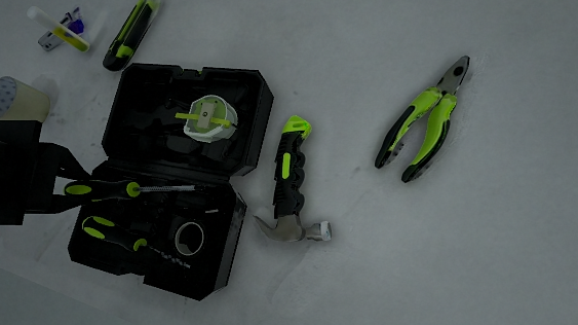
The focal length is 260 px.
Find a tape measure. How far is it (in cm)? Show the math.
Location: (207, 113)
Edges: (185, 133), (232, 108)
Size in pixels = √((232 - 185)² + (133 - 108)²) = 53 px
True size ≈ 7.2 cm
Distance = focal length · true size / size in pixels = 260 · 7.2 / 53 = 35.3 cm
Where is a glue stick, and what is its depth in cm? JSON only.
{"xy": [67, 33], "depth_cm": 45.0}
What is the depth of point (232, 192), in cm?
32.9
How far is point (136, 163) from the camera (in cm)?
37.4
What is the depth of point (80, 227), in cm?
37.8
